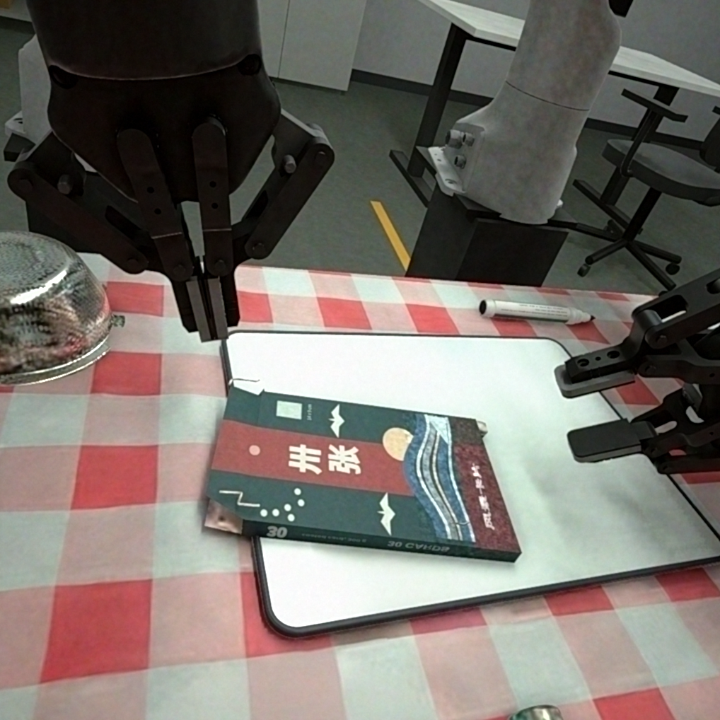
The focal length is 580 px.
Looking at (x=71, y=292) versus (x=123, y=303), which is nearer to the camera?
(x=71, y=292)

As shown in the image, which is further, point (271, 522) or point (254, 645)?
point (271, 522)

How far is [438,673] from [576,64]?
0.632 meters

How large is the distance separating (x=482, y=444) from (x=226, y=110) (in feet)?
0.824

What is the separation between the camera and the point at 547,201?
73.9 cm

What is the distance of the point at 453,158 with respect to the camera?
31.72 inches

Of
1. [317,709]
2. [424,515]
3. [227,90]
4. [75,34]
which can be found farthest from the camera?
[424,515]

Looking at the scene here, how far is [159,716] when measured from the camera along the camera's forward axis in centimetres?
23.0

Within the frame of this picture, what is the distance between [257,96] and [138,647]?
0.750 feet

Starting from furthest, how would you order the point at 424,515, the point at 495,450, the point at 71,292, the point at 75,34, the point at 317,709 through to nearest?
the point at 495,450, the point at 71,292, the point at 424,515, the point at 317,709, the point at 75,34

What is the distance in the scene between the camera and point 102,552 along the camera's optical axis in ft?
0.896

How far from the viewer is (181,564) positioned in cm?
27.8

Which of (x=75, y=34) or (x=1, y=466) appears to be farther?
(x=1, y=466)

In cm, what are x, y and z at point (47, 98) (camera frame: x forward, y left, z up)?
(54.0, 29.3, 24.5)

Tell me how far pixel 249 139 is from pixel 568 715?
0.962 ft

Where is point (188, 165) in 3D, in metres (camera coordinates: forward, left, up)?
(0.225, 0.067, 0.076)

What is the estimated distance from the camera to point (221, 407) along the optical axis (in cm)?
36.7

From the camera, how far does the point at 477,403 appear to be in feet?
1.395

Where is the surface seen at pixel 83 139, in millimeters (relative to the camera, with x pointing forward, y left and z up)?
(210, 101, 80)

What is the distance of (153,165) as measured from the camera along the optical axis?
21.4cm

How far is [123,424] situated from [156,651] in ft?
0.445

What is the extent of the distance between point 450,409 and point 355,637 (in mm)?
182

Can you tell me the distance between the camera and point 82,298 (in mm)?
366
